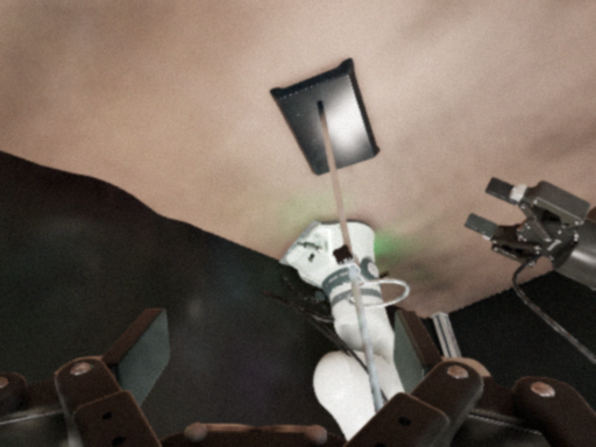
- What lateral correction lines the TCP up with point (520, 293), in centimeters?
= right 25.3
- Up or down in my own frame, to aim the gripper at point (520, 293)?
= down
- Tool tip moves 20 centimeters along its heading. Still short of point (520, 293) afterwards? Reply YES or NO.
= YES
